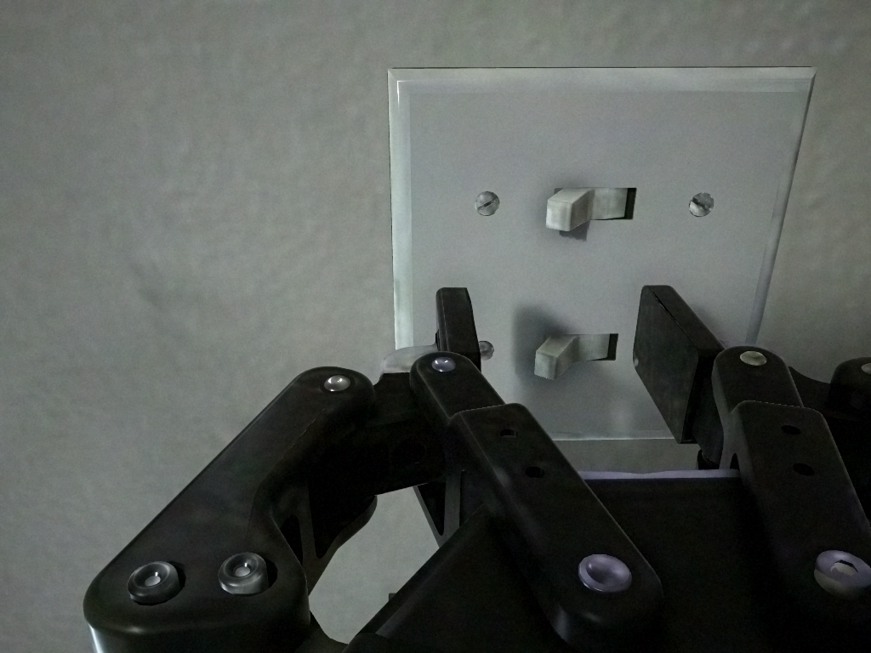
The light switch at column 551, row 357 — depth? No need to be exact. 0.21 m
my fingertips and the point at column 407, row 513, less than 0.054 m apart? no
gap between jaw tips and the point at column 18, row 173? No need to be exact. 0.15 m
